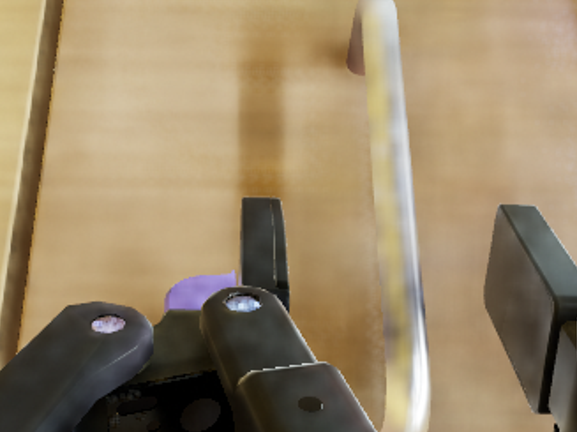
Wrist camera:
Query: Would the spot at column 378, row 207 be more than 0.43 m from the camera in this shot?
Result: no
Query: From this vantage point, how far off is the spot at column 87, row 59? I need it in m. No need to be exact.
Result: 0.23 m
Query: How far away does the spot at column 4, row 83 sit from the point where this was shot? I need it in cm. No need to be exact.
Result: 22 cm
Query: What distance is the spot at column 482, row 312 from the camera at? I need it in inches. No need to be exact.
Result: 8 in
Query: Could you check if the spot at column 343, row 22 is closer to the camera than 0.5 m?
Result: yes
